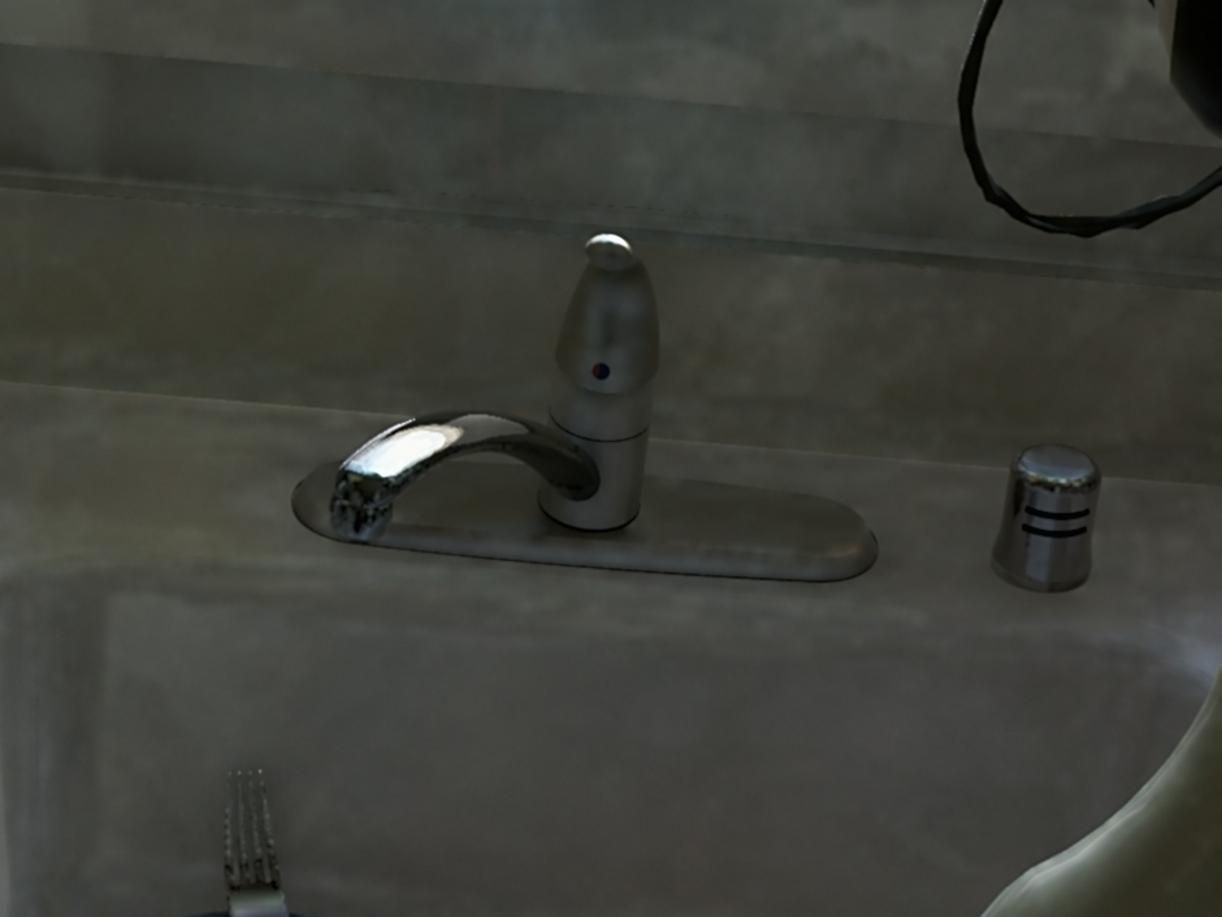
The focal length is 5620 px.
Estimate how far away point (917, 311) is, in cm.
254.2
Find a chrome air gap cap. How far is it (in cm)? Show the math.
Pixel: (1046, 535)
Opposite edges: (1037, 592), (1054, 443)
Span in pixels = sqrt((1054 - 1037)^2 + (592 - 443)^2) = 150 px
Physical span: about 6.6 cm
Distance from the camera = focal length * physical span / span in pixels = 5620 * 6.6 / 150 = 247.3 cm
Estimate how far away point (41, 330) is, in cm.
256.2
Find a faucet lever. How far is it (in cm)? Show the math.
Pixel: (605, 307)
Opposite edges: (565, 313), (657, 313)
Span in pixels = 657 - 565 = 92 px
Physical span: about 4.0 cm
Distance from the camera = focal length * physical span / span in pixels = 5620 * 4.0 / 92 = 244.3 cm
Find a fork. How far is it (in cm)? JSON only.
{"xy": [248, 908], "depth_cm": 244.5}
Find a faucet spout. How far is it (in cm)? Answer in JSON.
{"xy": [405, 456], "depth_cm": 224.1}
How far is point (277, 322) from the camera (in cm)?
255.6
